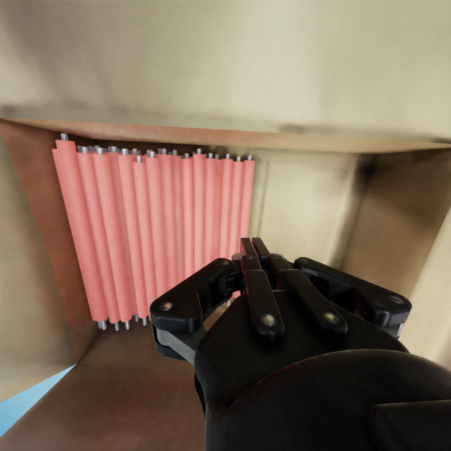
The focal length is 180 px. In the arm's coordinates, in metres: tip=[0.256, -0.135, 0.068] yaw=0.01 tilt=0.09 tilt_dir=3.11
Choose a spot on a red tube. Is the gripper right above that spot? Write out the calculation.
Red tube: at (235, 224)
Where the gripper would land: (243, 219)
Gap right in the picture: about -0.011 m
Gap up in the picture: about -0.008 m
Picture right, in the arm's axes = (cos(yaw), sin(yaw)) = (cos(0.01), sin(0.01)) = (1.000, 0.010)
Picture up, in the arm's axes = (-sin(yaw), cos(yaw)) = (-0.010, 1.000)
Move = gap right * picture right + gap up * picture up = -0.011 * (1.000, 0.010) + (-0.008) * (-0.010, 1.000) = (-0.011, -0.008) m
Goal = tip + move = (0.256, -0.135) + (-0.011, -0.008) = (0.245, -0.143) m
Distance to move = sqrt((-0.011)^2 + (-0.008)^2) = 0.014 m
Lined up (within 0.02 m)? 0.014 < 0.02, so yes
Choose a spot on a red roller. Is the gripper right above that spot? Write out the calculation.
Red roller: at (111, 207)
Where the gripper would land: (243, 219)
Gap right in the picture: about -0.155 m
Gap up in the picture: about 0.025 m
Picture right, in the arm's axes = (cos(yaw), sin(yaw)) = (cos(0.01), sin(0.01)) = (1.000, 0.010)
Picture up, in the arm's axes = (-sin(yaw), cos(yaw)) = (-0.010, 1.000)
Move = gap right * picture right + gap up * picture up = -0.155 * (1.000, 0.010) + 0.025 * (-0.010, 1.000) = (-0.155, 0.023) m
Goal = tip + move = (0.256, -0.135) + (-0.155, 0.023) = (0.101, -0.112) m
Distance to move = sqrt((-0.155)^2 + 0.023^2) = 0.157 m
Lined up (within 0.02 m)? 0.157 >= 0.02, so no
